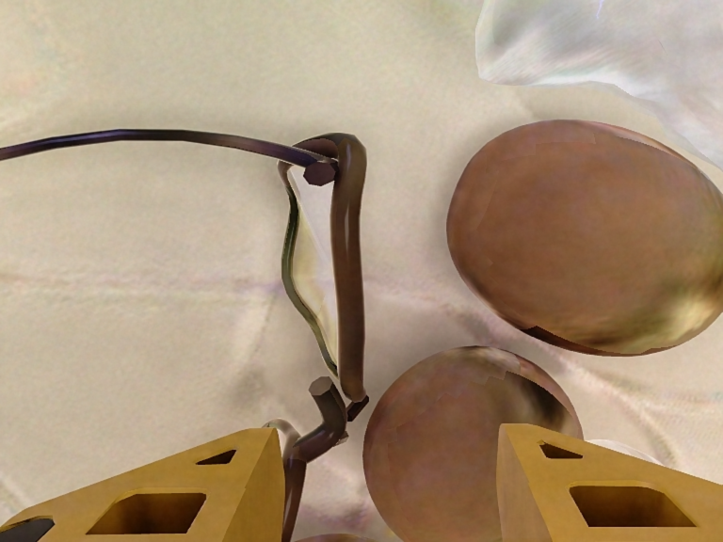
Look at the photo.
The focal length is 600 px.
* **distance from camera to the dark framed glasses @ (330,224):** 13.2cm
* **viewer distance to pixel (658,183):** 14.4cm
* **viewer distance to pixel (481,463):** 14.6cm
